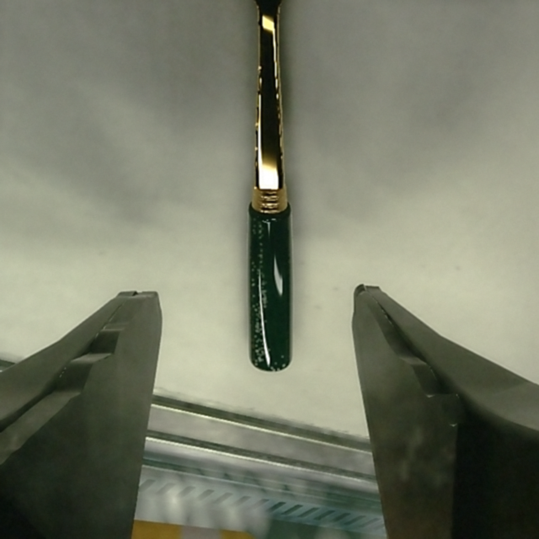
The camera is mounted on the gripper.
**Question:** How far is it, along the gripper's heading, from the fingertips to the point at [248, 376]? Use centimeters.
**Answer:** 1.9 centimeters

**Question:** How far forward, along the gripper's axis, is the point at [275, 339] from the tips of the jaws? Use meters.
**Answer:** 0.010 meters

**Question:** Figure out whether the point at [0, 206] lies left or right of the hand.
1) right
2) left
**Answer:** 2

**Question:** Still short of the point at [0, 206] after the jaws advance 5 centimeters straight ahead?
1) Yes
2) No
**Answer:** 2

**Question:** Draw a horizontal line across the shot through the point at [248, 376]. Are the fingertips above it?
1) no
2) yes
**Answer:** 2

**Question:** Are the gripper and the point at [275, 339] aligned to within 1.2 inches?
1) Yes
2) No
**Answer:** 2

